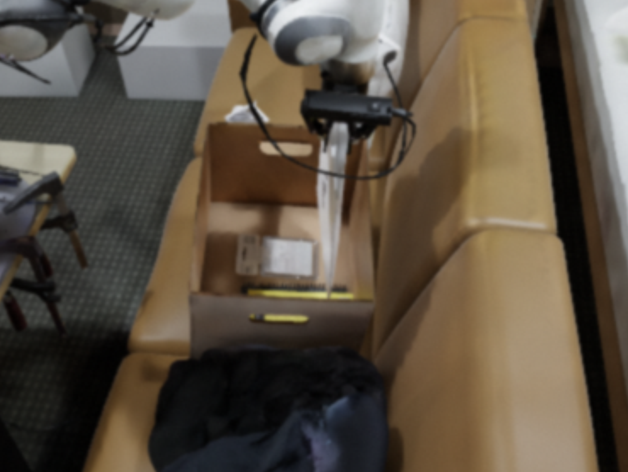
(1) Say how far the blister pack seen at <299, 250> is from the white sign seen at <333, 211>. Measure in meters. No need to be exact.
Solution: Approximately 0.4 m.
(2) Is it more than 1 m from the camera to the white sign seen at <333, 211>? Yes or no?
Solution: Yes.
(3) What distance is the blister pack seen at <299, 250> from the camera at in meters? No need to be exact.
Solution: Looks like 1.7 m.
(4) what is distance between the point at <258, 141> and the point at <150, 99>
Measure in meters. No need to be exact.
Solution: They're about 1.4 m apart.
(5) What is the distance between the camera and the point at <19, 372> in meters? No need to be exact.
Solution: The camera is 2.1 m from the point at <19, 372>.
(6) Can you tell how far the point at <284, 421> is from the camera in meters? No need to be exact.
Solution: The point at <284, 421> sits about 1.3 m away.
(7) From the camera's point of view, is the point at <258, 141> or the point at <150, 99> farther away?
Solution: It would be the point at <150, 99>.
